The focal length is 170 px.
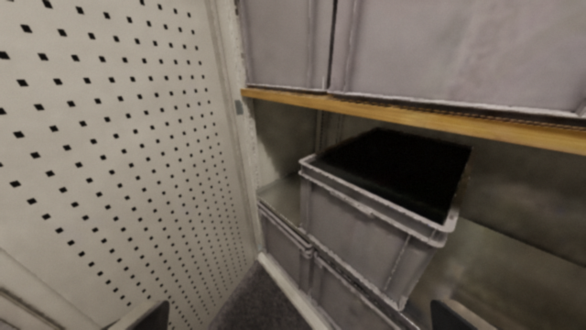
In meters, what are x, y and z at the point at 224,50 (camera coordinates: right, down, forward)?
(-0.243, -0.406, 0.613)

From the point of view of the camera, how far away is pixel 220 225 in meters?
0.760

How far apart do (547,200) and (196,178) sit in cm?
123.2

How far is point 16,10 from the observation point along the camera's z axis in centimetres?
26.4

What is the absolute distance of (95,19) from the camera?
333 millimetres

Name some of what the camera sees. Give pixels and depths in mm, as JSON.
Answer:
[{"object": "crate", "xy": [365, 205], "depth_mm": 433}]

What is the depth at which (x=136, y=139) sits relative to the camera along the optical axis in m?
0.430

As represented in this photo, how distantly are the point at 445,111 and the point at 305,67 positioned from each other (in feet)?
1.069

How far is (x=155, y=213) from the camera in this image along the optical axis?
0.506m

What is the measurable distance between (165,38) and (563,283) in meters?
1.358

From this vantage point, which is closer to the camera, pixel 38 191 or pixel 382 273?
pixel 38 191

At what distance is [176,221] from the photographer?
570 mm

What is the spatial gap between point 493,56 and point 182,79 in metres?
0.646

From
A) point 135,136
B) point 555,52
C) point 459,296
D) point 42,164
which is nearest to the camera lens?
point 555,52

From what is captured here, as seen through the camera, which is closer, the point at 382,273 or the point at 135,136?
the point at 135,136

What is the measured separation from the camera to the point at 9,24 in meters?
0.261

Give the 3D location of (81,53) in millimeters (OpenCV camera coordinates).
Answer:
(-401, -211, 326)

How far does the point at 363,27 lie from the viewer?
317mm
